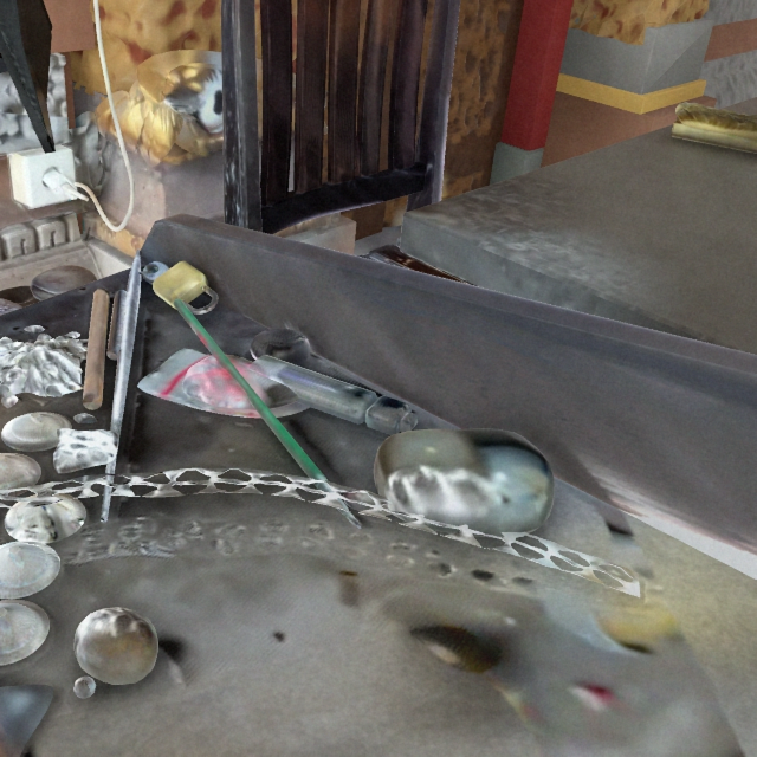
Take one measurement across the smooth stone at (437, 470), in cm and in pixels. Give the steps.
True span ≈ 7.2 cm
Endpoints: (374, 458), (554, 494)
Span in the image = √((554 − 374)² + (494 − 458)²) = 184 px
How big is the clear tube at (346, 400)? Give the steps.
True span ≈ 8.4 cm
Endpoints: (248, 367), (414, 424)
Span in the image = √((414 − 248)² + (424 − 367)²) = 176 px
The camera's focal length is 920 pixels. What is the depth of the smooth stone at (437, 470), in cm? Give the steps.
Depth = focal length × true span ÷ span in the image = 920 × 7.2 ÷ 184 = 36.0 cm
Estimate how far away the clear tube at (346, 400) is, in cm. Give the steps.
Depth = focal length × true span ÷ span in the image = 920 × 8.4 ÷ 176 = 43.9 cm
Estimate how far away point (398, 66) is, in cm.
145.9
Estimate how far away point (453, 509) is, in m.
0.35
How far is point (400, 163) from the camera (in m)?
1.56
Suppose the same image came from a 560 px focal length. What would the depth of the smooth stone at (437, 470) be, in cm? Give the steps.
Depth = focal length × true span ÷ span in the image = 560 × 7.2 ÷ 184 = 21.9 cm
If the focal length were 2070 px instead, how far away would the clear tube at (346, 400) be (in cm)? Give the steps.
Depth = focal length × true span ÷ span in the image = 2070 × 8.4 ÷ 176 = 98.8 cm
